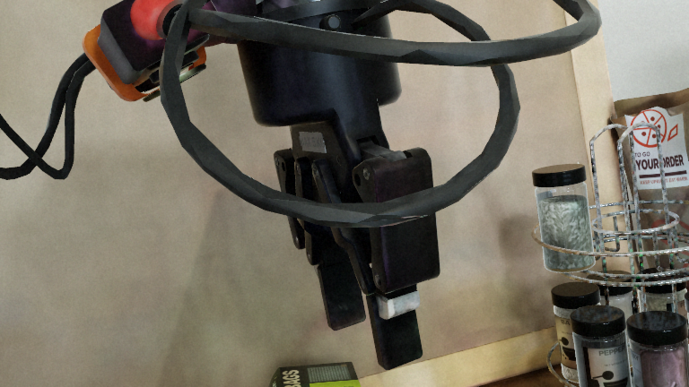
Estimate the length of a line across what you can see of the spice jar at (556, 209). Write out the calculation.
Actual size ≈ 4.2 cm
Endpoints: (537, 211), (588, 206)
Size in pixels = √((588 − 537)² + (211 − 206)²) = 51 px
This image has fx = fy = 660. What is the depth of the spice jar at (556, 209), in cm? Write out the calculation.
Depth = focal length × actual size ÷ size in pixels = 660 × 4.2 ÷ 51 = 54.4 cm
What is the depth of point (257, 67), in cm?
29.8
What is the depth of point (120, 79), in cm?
29.5
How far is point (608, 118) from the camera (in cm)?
72.2
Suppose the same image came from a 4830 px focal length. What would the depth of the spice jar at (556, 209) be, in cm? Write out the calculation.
Depth = focal length × actual size ÷ size in pixels = 4830 × 4.2 ÷ 51 = 397.8 cm
